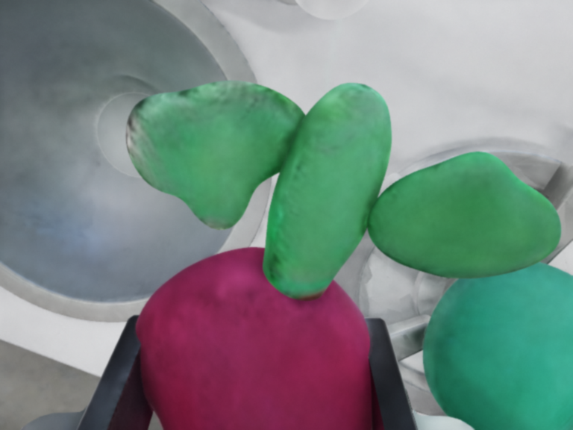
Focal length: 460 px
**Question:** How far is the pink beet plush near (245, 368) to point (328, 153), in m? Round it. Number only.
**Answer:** 0.04

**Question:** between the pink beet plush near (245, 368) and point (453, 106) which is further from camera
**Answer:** point (453, 106)

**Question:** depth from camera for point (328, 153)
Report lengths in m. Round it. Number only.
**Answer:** 0.08

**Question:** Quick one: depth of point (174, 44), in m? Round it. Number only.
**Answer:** 0.22

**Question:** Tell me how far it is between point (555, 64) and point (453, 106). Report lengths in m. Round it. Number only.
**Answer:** 0.04

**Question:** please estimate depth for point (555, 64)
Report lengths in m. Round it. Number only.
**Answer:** 0.18

